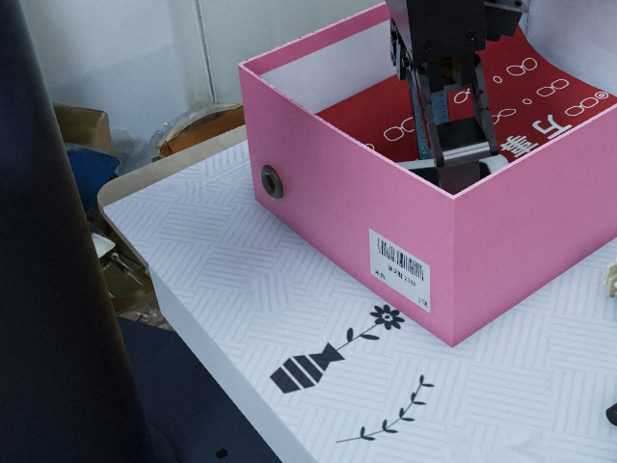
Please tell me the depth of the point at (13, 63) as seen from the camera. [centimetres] I'd say 62.0 centimetres.
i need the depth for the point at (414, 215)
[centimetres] That's 48.9 centimetres.
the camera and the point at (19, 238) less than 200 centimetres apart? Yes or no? Yes
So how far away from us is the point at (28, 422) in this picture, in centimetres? That's 77.4 centimetres.
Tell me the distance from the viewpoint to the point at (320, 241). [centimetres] The camera is 59.1 centimetres from the point at (320, 241).
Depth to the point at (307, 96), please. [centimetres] About 63.0 centimetres from the camera.
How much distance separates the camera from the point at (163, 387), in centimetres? 107.1 centimetres or so.
